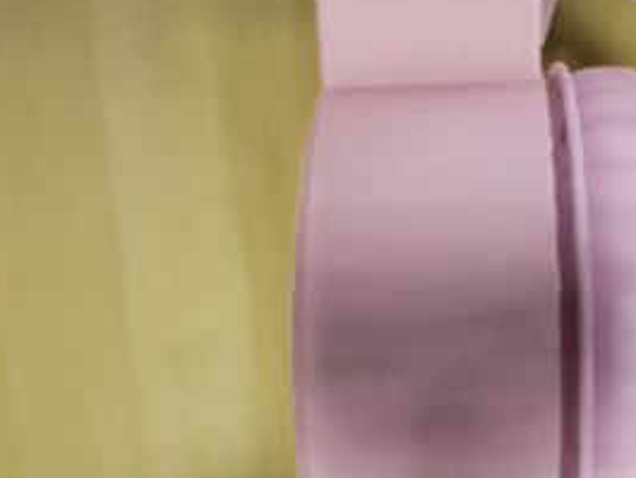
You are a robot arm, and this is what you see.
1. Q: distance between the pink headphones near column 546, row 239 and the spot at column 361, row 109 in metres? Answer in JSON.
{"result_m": 0.033}
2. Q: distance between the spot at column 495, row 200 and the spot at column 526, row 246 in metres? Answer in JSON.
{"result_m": 0.007}
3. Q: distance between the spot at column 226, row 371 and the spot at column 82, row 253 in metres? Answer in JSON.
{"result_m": 0.038}
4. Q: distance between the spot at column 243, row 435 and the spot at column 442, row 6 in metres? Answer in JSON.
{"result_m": 0.119}
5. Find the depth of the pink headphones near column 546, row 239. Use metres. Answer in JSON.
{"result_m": 0.113}
